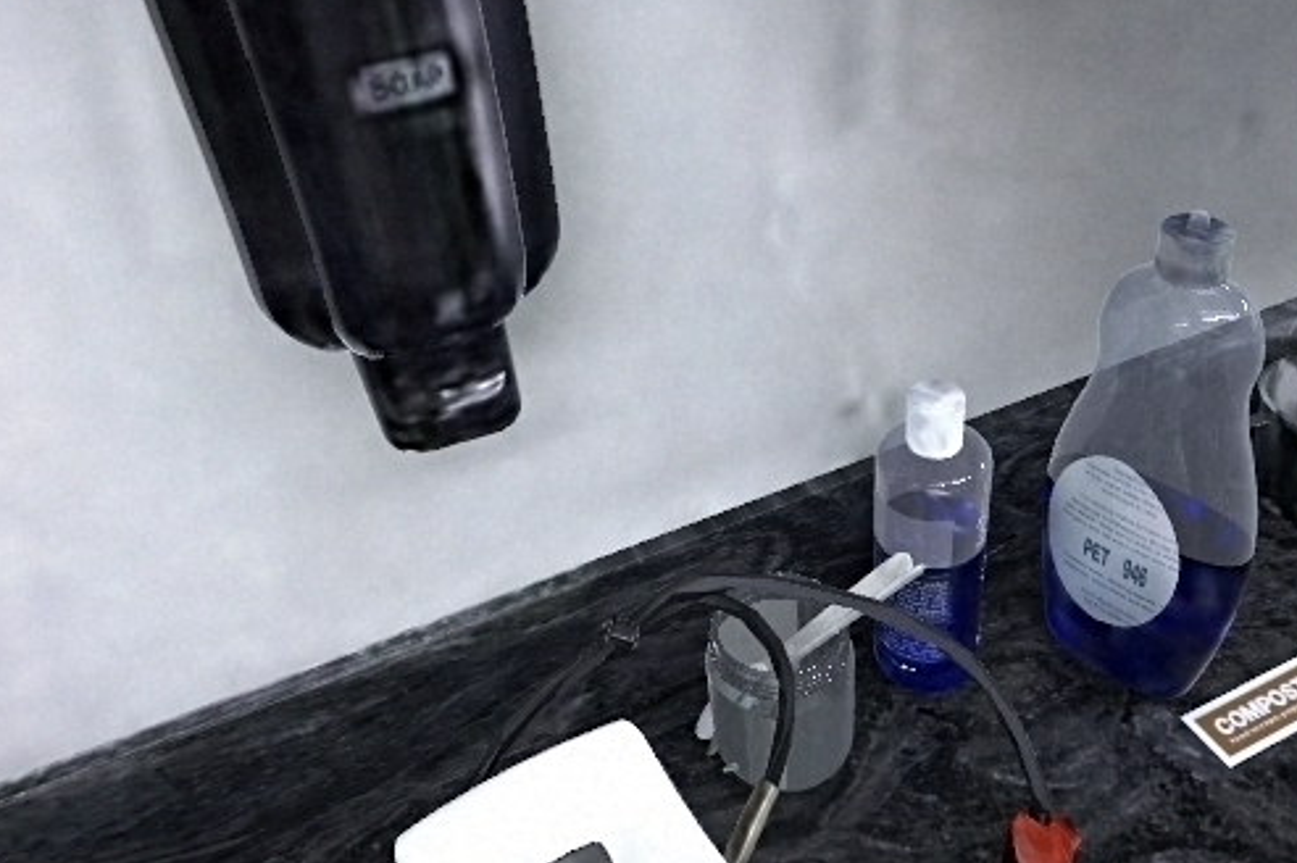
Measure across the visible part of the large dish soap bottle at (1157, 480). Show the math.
Physical size: about 9.9 cm
Opposite edges: (1049, 459), (1257, 501)
Size in the image = sqrt((1257 - 1049)^2 + (501 - 459)^2) = 212 px
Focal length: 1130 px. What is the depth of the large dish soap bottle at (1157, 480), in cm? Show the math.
Depth = focal length * physical size / size in the image = 1130 * 9.9 / 212 = 52.8 cm
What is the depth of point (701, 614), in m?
0.61
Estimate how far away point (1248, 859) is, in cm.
52.5
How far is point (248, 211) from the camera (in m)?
0.32
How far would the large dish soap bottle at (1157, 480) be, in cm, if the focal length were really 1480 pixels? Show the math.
Depth = focal length * physical size / size in the image = 1480 * 9.9 / 212 = 69.1 cm
